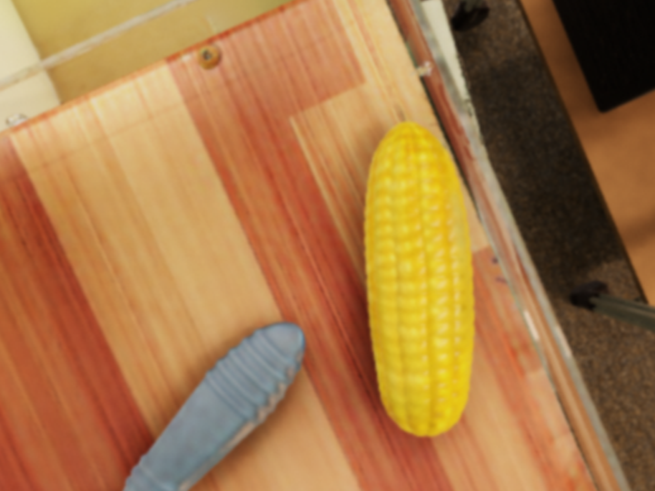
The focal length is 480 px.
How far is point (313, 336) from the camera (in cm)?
16.7
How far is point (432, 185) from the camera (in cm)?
13.4
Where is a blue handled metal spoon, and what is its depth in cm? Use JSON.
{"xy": [265, 371], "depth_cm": 15.4}
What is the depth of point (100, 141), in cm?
16.4
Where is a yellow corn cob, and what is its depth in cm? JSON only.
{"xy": [419, 369], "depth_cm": 13.8}
